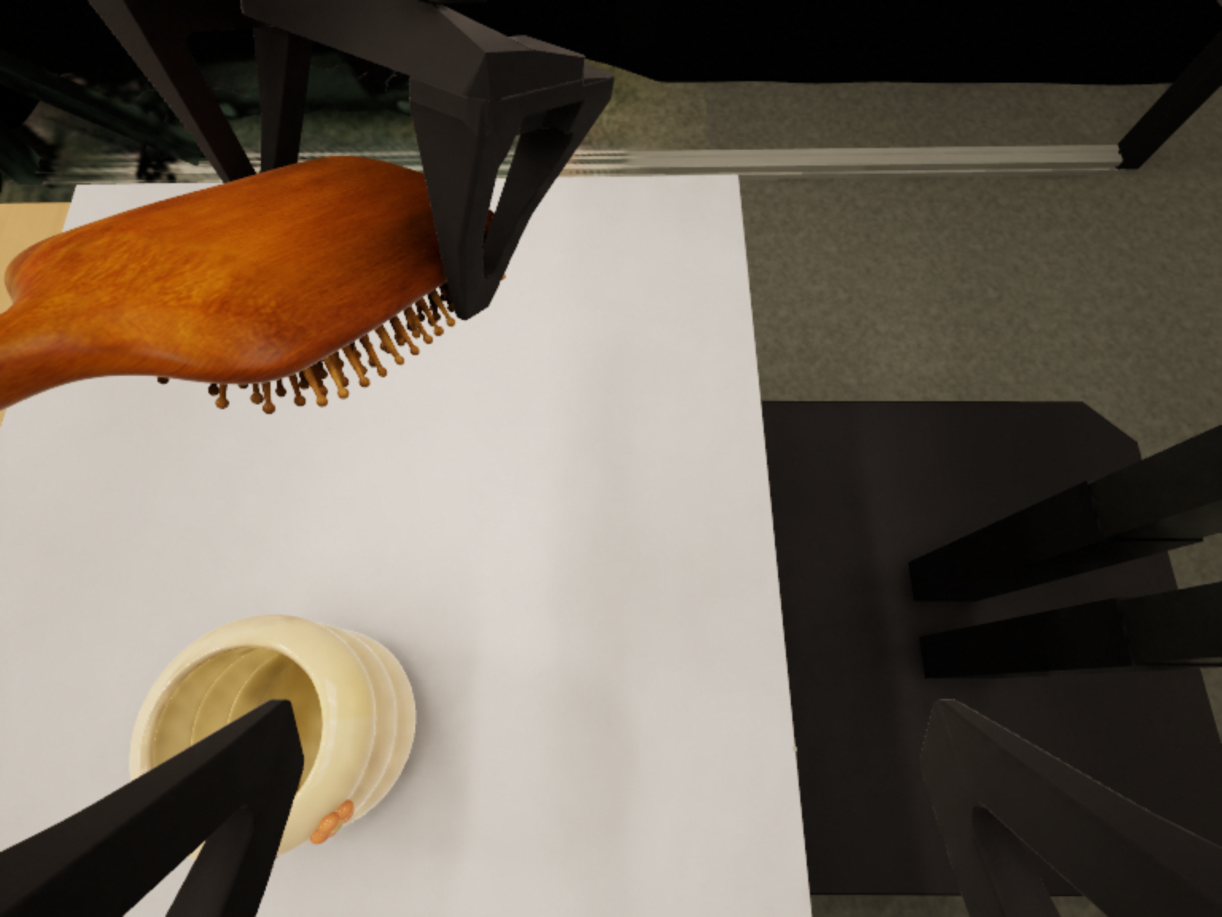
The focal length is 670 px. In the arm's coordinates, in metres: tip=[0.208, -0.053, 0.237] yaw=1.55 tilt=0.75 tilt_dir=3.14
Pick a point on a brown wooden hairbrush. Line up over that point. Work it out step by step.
Brown wooden hairbrush: pixel (91, 311)
Spot straight below the gripper: (613, 706)
Gap right in the picture ≈ -0.110 m
Gap up in the picture ≈ 0.081 m
Picture right, in the arm's axes = (cos(yaw), sin(yaw)) = (cos(1.55), sin(1.55)) = (0.021, 1.000)
Picture up, in the arm's axes = (-sin(yaw), cos(yaw)) = (-1.000, 0.021)
Move = gap right × picture right + gap up × picture up = -0.110 × (0.021, 1.000) + 0.081 × (-1.000, 0.021) = (-0.083, -0.108) m
New position = tip + move = (0.208, -0.053) + (-0.083, -0.108) = (0.125, -0.161) m
Distance to move = √((-0.083)² + (-0.108)²) = 0.136 m
Lined up to begin with (within 0.02 m)? 0.136 ≥ 0.02, so no
